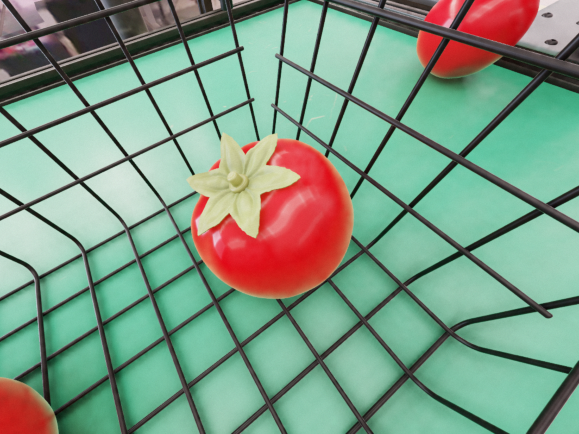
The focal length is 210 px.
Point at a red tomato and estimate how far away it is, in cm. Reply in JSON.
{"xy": [273, 202], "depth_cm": 6.7}
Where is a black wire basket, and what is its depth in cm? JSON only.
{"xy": [547, 62], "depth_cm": 4.9}
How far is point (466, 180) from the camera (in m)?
0.142
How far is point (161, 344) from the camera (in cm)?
10.7
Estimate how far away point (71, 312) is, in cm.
11.9
